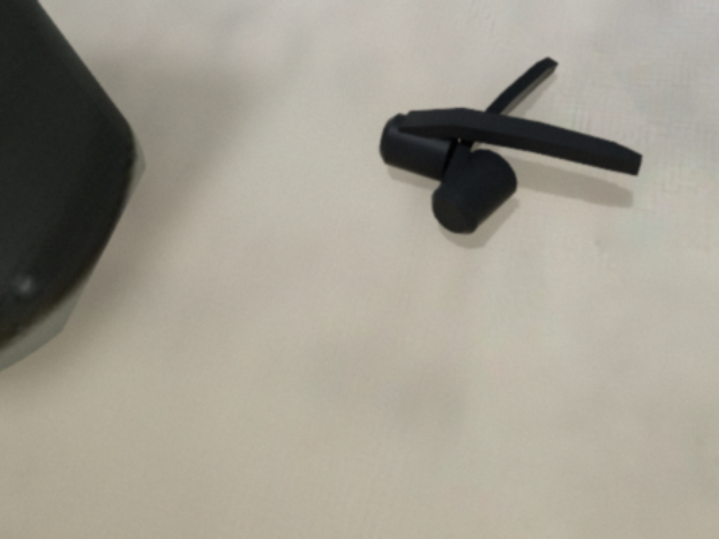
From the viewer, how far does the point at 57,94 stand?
0.11 m

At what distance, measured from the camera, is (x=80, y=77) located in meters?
0.12

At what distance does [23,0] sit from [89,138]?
1.01 inches

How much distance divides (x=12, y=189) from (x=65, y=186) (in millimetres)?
12

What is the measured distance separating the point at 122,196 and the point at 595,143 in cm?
9.6

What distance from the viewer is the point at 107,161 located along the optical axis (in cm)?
12.5

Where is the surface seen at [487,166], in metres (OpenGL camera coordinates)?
(0.024, 0.019, -0.113)

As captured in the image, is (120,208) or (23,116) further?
(120,208)

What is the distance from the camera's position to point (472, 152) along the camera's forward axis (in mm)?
117

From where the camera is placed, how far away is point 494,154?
0.11 metres

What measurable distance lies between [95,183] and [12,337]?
33 millimetres

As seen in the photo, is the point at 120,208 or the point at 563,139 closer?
the point at 563,139

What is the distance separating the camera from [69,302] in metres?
0.12

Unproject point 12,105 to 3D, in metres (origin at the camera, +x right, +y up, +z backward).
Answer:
(-0.056, 0.027, -0.102)

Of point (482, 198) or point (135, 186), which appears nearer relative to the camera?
point (482, 198)

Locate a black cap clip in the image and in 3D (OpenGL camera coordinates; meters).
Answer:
[486,189], at (0.023, 0.015, -0.111)

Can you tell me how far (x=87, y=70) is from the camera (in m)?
0.12

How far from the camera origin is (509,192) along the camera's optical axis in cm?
11.5
